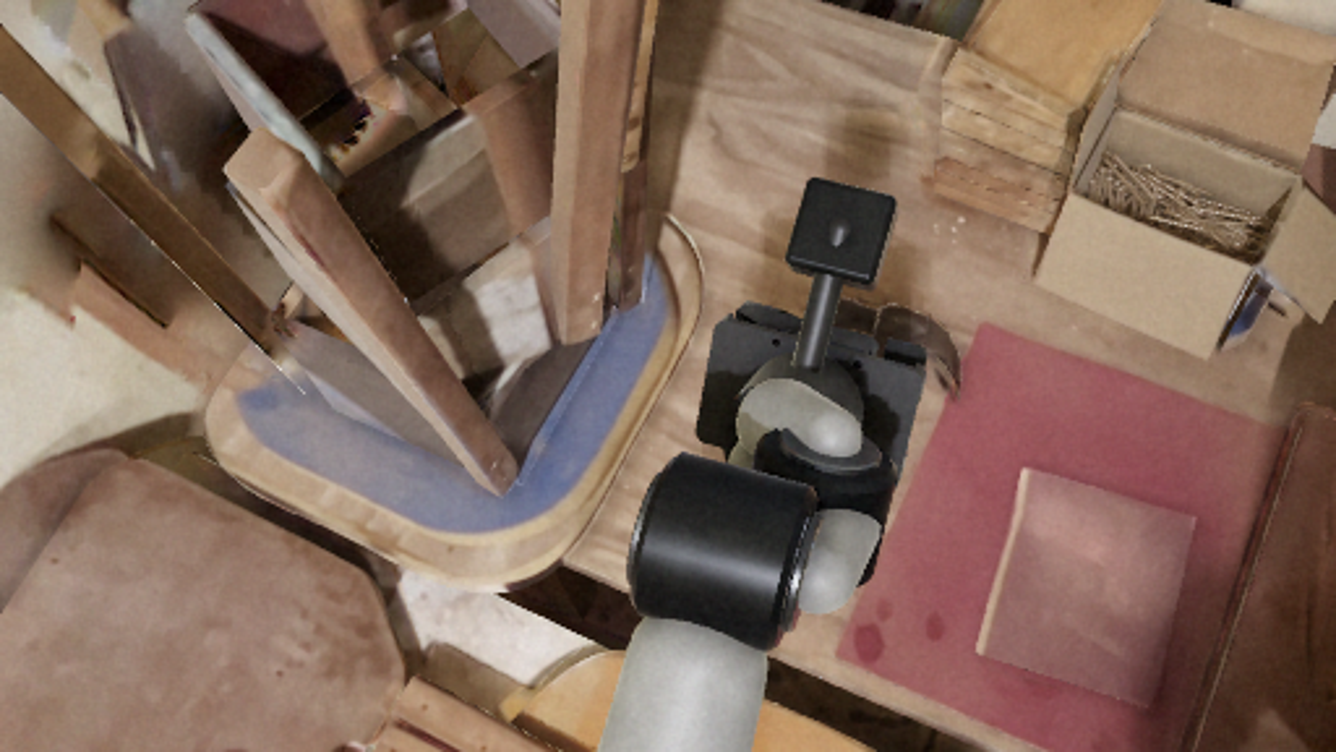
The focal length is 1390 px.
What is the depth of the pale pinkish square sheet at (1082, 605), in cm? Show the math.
Physical size ≈ 13.6 cm
Endpoints: (1063, 681), (1113, 491)
Apparent size = √((1113 − 1063)² + (681 − 491)²) = 196 px
Distance from the camera = focal length × physical size / apparent size = 1390 × 13.6 / 196 = 96.4 cm
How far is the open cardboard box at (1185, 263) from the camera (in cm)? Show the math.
Physical size ≈ 14.1 cm
Endpoints: (1153, 338), (1237, 149)
Apparent size = √((1237 − 1153)² + (338 − 149)²) = 207 px
Distance from the camera = focal length × physical size / apparent size = 1390 × 14.1 / 207 = 94.7 cm
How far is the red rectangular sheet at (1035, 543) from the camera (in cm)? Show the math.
Physical size ≈ 21.8 cm
Endpoints: (903, 497), (1223, 610)
Apparent size = √((1223 − 903)² + (610 − 497)²) = 339 px
Distance from the camera = focal length × physical size / apparent size = 1390 × 21.8 / 339 = 89.4 cm
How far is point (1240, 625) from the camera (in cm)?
86.9
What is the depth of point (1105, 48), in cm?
94.5
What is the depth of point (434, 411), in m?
0.785
